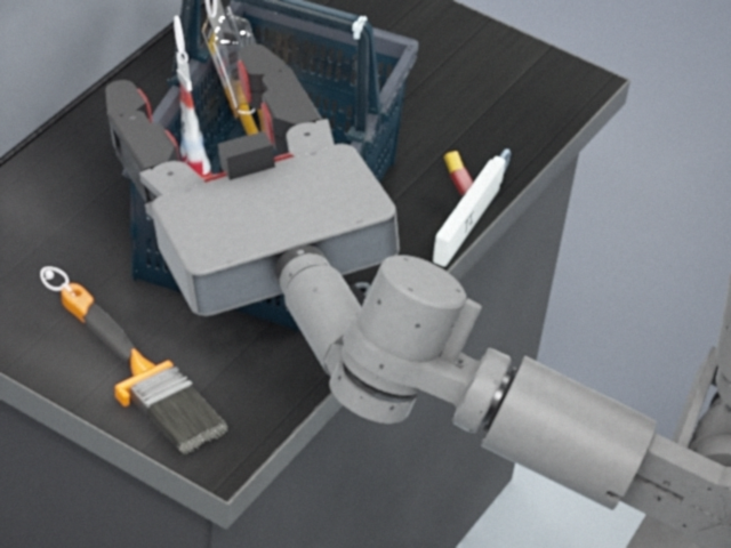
Seen from the camera, pixel (523, 200) lies at a depth of 7.4 ft.
Seen from the camera, the dark blue crate located at (366, 136) lies at a depth of 6.7 ft.
Seen from the camera, pixel (478, 13) lies at a depth of 8.1 ft.
Seen from the camera, pixel (158, 234) lies at a depth of 5.8 ft.
Seen from the camera, pixel (432, 153) lies at a depth of 7.5 ft.
Seen from the camera, pixel (101, 507) lies at a depth of 6.8 ft.
Between pixel (5, 159) and pixel (555, 460), the one closer to the camera is pixel (555, 460).
The segment joining pixel (555, 460) and the dark blue crate located at (366, 136) has a length of 1.9 ft.
